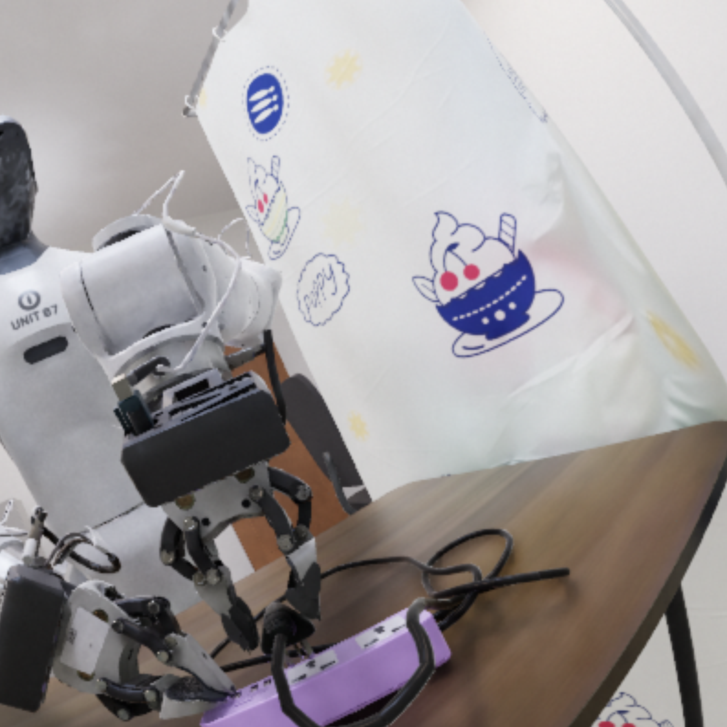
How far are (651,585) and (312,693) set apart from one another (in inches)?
8.41

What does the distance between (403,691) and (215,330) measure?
0.24m

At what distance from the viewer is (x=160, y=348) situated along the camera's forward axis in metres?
0.28

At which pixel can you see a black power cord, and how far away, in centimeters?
[469,590], 29.2 centimeters

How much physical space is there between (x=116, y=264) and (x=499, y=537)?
40.0 centimetres

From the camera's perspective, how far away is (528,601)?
11.98 inches

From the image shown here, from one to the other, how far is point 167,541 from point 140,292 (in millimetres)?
159

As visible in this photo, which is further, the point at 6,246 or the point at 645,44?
the point at 6,246

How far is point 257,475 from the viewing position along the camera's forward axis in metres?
0.28

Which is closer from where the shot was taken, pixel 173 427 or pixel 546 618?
pixel 173 427

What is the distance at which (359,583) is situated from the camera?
0.48 m

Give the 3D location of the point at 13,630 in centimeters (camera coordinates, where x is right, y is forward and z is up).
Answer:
(-15.5, 15.9, -11.7)

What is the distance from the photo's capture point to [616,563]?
294mm

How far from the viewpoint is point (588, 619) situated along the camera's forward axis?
0.25 metres

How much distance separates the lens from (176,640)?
0.849 feet

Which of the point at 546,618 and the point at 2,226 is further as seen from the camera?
the point at 2,226

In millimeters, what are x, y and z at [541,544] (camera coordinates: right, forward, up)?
(152, 383, -150)

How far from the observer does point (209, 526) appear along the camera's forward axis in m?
0.27
